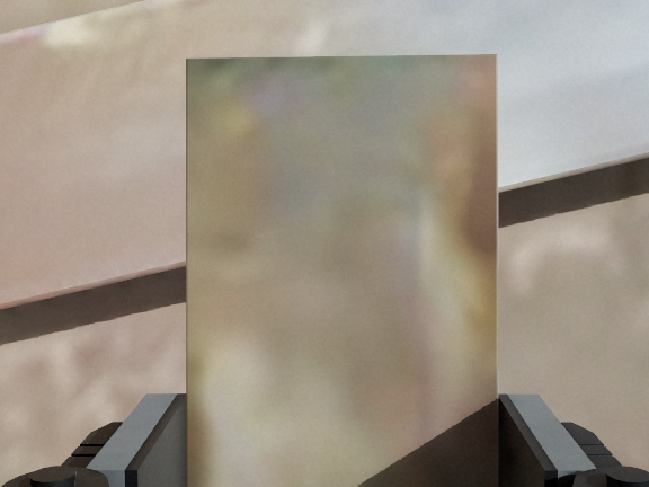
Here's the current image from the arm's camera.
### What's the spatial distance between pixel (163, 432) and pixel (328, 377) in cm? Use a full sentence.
The 3D distance between pixel (163, 432) and pixel (328, 377) comes to 2.8 cm.

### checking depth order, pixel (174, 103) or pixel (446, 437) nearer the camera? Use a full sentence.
Of pixel (174, 103) and pixel (446, 437), the lower depth value goes to pixel (446, 437).

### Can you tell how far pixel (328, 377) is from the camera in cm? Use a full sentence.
Pixel (328, 377) sits 13.7 cm from the camera.

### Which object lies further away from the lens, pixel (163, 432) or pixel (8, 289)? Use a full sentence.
Between pixel (163, 432) and pixel (8, 289), the more distant from the lens is pixel (8, 289).

